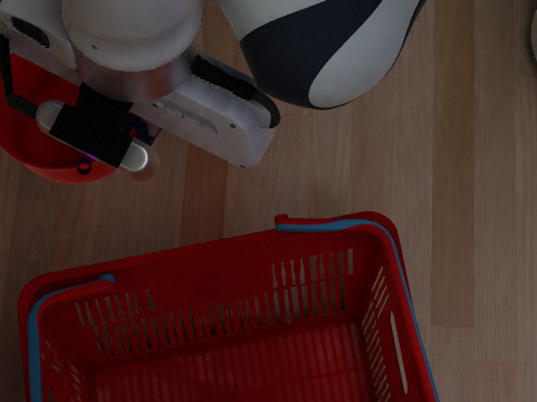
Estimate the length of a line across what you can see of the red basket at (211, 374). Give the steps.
Real span ≈ 29.1 cm
Opposite edges: (17, 309), (414, 309)
Span in pixels = 414 − 17 = 397 px
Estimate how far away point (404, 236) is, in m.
1.340
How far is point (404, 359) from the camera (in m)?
1.164
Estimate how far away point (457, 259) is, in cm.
133.2
